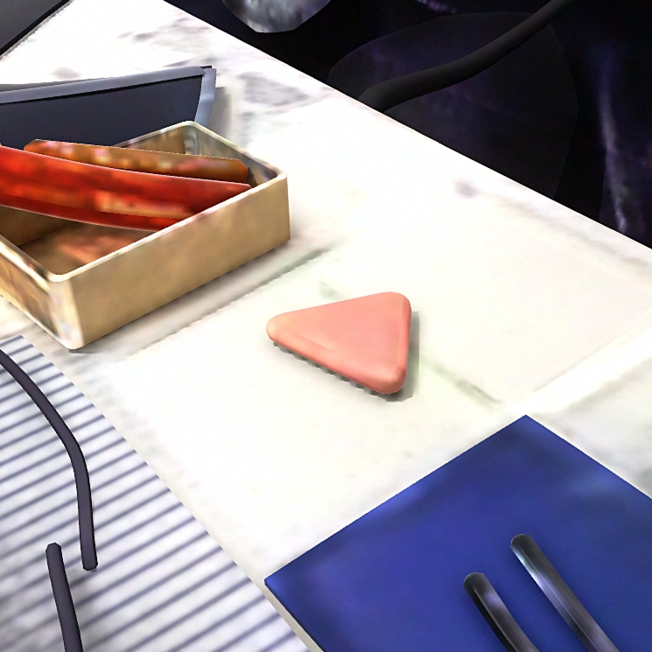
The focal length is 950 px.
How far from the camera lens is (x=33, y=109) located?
0.37 m

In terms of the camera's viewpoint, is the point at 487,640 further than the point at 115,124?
No

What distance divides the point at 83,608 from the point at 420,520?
2.93 inches

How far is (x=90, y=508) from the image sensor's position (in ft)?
0.72

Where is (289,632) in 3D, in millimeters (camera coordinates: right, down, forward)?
(-7, 61, 191)

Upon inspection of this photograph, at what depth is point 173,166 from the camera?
303 millimetres

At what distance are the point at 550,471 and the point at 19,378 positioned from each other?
136 mm

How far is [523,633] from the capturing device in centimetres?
18.5

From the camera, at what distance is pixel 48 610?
0.648ft

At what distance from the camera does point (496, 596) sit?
191 millimetres

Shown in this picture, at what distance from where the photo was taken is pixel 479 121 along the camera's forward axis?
1.09 m

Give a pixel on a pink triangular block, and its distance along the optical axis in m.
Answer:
[325, 334], 0.262 m

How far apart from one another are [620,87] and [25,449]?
3.157 ft

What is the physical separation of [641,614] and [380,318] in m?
0.11

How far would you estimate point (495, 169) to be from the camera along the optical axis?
108.4cm

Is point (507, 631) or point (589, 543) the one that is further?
point (589, 543)

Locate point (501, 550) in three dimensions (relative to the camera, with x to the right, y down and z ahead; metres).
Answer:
(0.038, 0.049, 0.206)

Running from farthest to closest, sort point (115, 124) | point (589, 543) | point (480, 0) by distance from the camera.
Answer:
1. point (480, 0)
2. point (115, 124)
3. point (589, 543)
